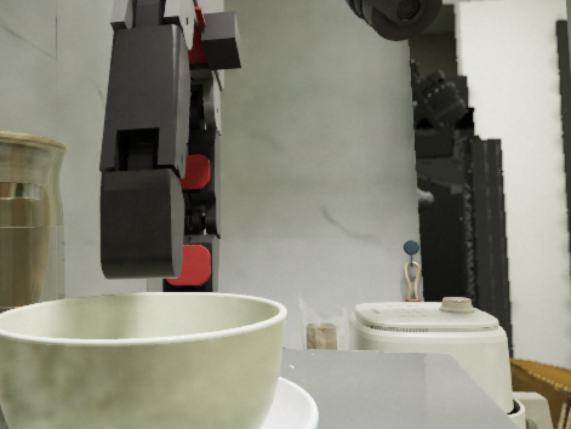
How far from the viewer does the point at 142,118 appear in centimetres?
27.6

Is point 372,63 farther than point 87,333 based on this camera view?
Yes

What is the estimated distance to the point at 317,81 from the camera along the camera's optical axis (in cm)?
110.5

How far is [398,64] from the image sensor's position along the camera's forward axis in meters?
1.09

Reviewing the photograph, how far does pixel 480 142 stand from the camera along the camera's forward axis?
3.523 ft

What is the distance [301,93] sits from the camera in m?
1.11

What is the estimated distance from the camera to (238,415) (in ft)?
0.74

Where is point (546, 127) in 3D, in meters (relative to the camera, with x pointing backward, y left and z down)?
(-1.067, -0.488, -0.166)

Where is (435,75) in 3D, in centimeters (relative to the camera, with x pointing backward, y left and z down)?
(-108.1, -29.3, -27.6)

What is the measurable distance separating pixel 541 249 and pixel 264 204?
0.53 meters

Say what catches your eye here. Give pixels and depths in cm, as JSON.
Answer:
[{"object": "pale green bowl", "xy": [143, 353], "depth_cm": 20.0}]

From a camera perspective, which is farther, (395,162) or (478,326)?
(395,162)

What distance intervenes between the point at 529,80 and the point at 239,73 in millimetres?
565

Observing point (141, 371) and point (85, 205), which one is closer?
point (141, 371)

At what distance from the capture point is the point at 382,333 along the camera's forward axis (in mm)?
705

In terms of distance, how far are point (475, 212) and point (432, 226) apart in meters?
0.08

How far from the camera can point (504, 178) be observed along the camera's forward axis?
3.510 ft

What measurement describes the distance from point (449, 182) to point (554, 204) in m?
0.19
